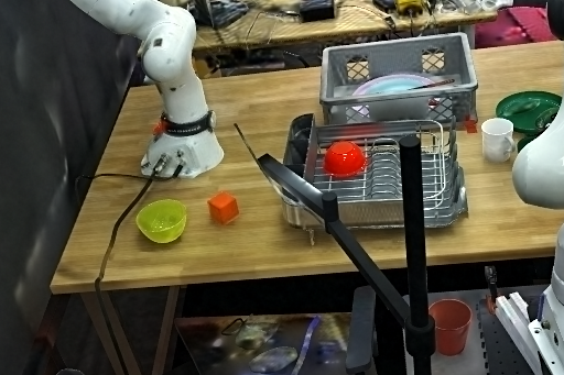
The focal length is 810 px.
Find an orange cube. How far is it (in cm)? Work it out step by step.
Pixel: (225, 214)
Edges: (215, 195), (231, 220)
Apparent size = sqrt((231 - 215)**2 + (220 - 195)**2) = 30 px
True size ~ 7.1 cm
Depth = focal length * true size / apparent size = 810 * 7.1 / 30 = 191.7 cm
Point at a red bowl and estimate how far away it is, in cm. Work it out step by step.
Pixel: (345, 157)
Edges: (324, 158), (366, 158)
Apparent size = 366 - 324 = 42 px
True size ~ 10.3 cm
Depth = focal length * true size / apparent size = 810 * 10.3 / 42 = 198.6 cm
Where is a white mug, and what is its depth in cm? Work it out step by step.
Pixel: (495, 140)
Edges: (497, 118), (499, 162)
Apparent size = sqrt((499 - 497)**2 + (162 - 118)**2) = 44 px
True size ~ 10.7 cm
Depth = focal length * true size / apparent size = 810 * 10.7 / 44 = 197.0 cm
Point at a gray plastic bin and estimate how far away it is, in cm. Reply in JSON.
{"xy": [335, 67], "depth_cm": 231.7}
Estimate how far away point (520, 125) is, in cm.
205.9
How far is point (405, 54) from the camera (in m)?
2.272
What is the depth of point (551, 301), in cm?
138.5
